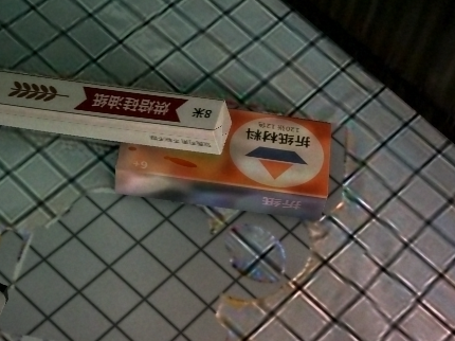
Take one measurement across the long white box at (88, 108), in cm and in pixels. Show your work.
Actual size ≈ 5.4 cm
Opposite edges: (85, 136), (92, 82)
Apparent size = √((92 − 85)² + (136 − 82)²) = 54 px
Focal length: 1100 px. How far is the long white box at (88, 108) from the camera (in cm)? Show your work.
Depth = focal length × actual size / apparent size = 1100 × 5.4 / 54 = 110.0 cm
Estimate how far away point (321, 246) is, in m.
1.121
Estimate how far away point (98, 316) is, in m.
1.034
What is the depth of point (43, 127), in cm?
108.8
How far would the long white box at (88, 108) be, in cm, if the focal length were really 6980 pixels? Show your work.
Depth = focal length × actual size / apparent size = 6980 × 5.4 / 54 = 698.0 cm
